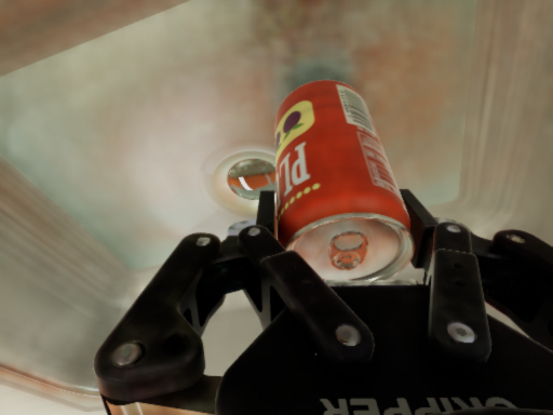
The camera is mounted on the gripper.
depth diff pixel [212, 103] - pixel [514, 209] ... -4 centimeters
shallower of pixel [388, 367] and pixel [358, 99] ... Pixel [388, 367]
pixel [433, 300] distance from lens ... 8 centimeters
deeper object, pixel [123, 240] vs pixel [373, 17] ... Pixel [123, 240]
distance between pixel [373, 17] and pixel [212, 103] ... 11 centimeters
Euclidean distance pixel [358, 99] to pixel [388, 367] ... 14 centimeters
